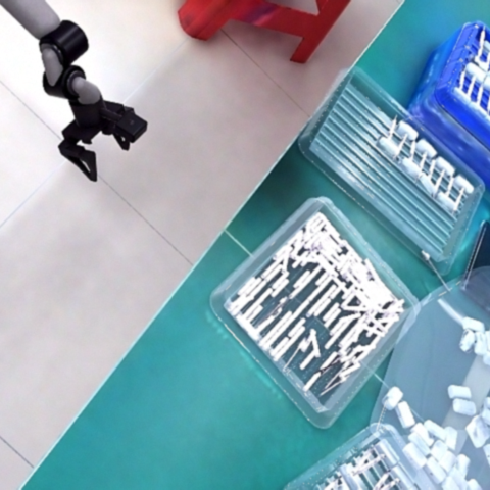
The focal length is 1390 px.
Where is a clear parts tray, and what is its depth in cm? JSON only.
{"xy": [336, 397], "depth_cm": 177.1}
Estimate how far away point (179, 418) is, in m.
1.630
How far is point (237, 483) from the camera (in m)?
1.634
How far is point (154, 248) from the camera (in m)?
2.748
